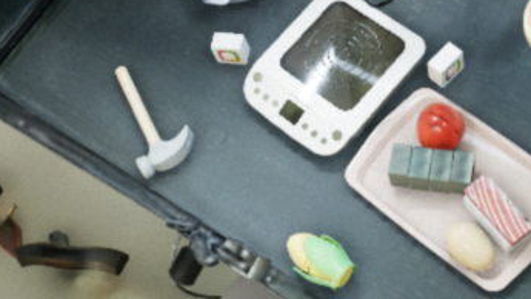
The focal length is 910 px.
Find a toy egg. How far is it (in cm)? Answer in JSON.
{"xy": [465, 244], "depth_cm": 92.9}
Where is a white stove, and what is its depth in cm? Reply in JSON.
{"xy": [331, 39], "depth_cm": 107.1}
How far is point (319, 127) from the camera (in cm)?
102.8
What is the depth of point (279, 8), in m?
1.14
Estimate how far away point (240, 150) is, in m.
1.06
